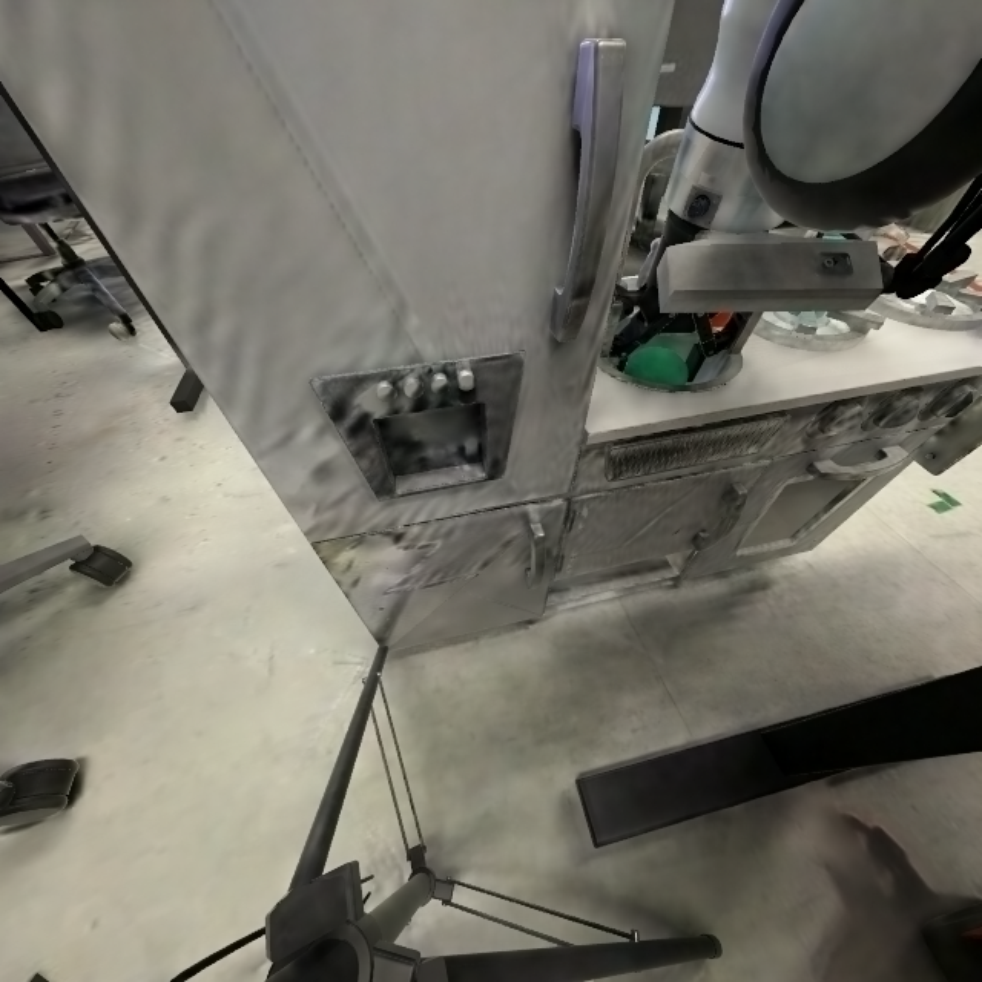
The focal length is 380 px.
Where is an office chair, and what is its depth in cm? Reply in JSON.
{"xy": [20, 794], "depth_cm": 48.6}
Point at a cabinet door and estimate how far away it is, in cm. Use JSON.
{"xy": [600, 523], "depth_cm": 44.9}
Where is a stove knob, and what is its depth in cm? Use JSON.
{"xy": [843, 419], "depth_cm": 39.3}
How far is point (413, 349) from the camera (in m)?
0.242
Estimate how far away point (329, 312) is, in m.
0.215
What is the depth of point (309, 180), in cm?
17.3
